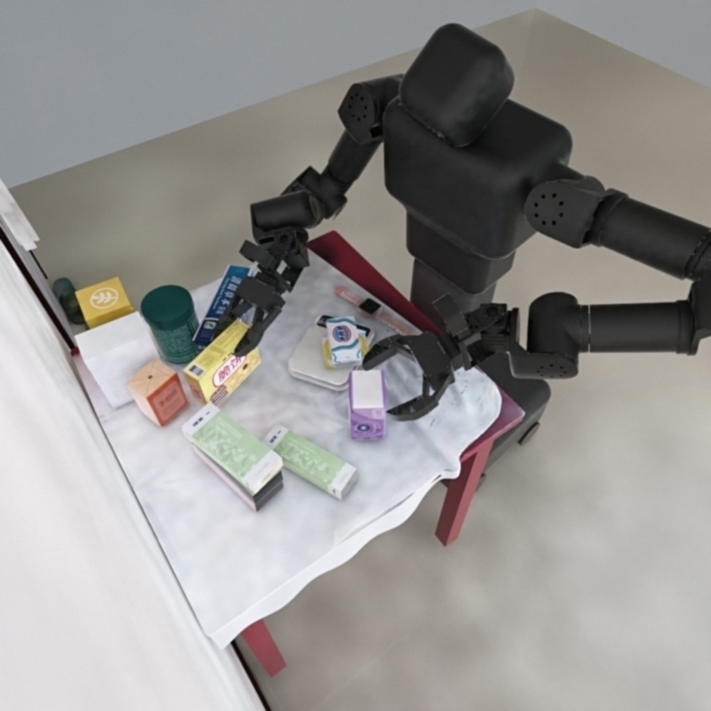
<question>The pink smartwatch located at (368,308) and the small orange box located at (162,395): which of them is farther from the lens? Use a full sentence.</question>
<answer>Out of the pink smartwatch located at (368,308) and the small orange box located at (162,395), the one further from the camera is the pink smartwatch.</answer>
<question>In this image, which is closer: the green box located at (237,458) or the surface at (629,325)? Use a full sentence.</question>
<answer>Between the green box located at (237,458) and the surface at (629,325), the one more in the foreground is the surface at (629,325).</answer>
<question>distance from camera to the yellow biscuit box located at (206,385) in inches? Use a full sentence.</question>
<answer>From where the picture was taken, the yellow biscuit box located at (206,385) is about 42.6 inches away.</answer>
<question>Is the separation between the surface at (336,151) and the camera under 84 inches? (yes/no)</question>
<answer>yes</answer>
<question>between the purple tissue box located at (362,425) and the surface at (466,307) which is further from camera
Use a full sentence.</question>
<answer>As for the purple tissue box located at (362,425) and the surface at (466,307), the farther away is the surface at (466,307).</answer>
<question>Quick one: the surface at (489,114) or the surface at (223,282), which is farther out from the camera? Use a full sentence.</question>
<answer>Of the surface at (223,282) and the surface at (489,114), the camera is farther from the surface at (223,282).</answer>
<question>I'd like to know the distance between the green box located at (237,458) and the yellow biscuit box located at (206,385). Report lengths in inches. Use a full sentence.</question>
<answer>Measured point to point, the green box located at (237,458) and the yellow biscuit box located at (206,385) are 6.4 inches apart.</answer>
